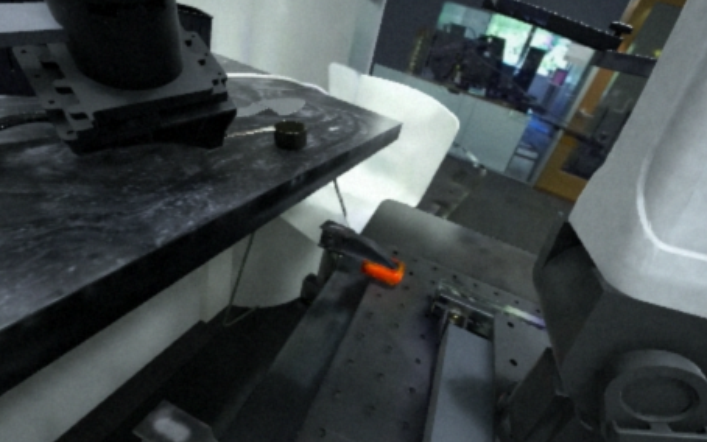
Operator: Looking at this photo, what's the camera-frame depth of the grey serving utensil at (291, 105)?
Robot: 53 cm
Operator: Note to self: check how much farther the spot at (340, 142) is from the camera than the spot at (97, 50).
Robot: 27 cm
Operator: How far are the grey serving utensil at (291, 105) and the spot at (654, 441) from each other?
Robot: 55 cm
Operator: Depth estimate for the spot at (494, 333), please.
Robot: 27 cm
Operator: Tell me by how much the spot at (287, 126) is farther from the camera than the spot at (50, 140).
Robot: 10 cm
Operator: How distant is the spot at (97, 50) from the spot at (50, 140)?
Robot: 17 cm
